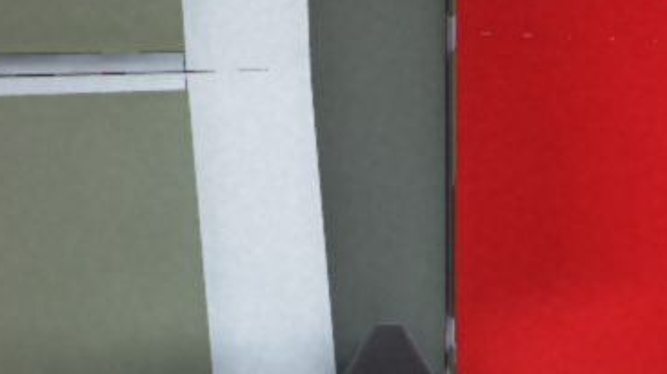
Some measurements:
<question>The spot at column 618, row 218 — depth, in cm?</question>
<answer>13.0 centimetres</answer>
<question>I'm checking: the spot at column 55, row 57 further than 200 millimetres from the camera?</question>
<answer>nope</answer>
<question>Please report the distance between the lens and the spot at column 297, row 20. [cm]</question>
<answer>10.9 centimetres</answer>
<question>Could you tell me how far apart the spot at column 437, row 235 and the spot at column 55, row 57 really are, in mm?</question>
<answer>59 millimetres</answer>
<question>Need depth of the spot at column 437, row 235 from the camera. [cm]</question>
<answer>12.3 centimetres</answer>
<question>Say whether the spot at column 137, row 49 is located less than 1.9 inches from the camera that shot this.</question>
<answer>nope</answer>
